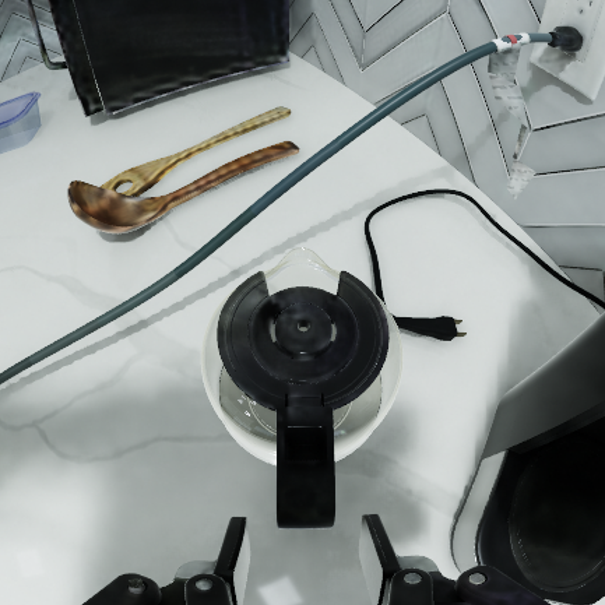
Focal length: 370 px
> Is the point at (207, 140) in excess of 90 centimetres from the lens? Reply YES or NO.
NO
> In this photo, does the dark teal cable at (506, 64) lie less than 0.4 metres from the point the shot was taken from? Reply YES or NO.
YES
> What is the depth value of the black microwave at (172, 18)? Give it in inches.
Looking through the camera, the black microwave at (172, 18) is about 16.3 inches away.
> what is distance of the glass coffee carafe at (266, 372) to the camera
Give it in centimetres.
The depth of the glass coffee carafe at (266, 372) is 18.8 centimetres.
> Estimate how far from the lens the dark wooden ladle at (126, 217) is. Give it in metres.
The dark wooden ladle at (126, 217) lies at roughly 0.366 metres from the camera.
